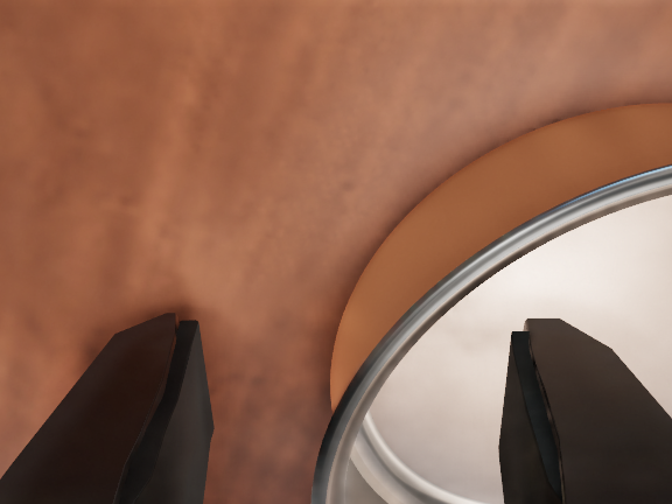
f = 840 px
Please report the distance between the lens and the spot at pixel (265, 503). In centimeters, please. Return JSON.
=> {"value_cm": 15}
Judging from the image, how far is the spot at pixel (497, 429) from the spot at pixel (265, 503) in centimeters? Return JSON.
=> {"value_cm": 4}
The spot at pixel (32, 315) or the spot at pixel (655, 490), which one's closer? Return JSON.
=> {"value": "spot at pixel (655, 490)"}
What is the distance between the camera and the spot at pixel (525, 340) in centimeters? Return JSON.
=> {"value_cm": 11}
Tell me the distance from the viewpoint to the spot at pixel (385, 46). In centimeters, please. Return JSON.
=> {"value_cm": 11}
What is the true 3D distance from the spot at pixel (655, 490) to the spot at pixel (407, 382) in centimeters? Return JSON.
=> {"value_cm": 6}
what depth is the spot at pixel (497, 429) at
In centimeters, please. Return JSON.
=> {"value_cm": 15}
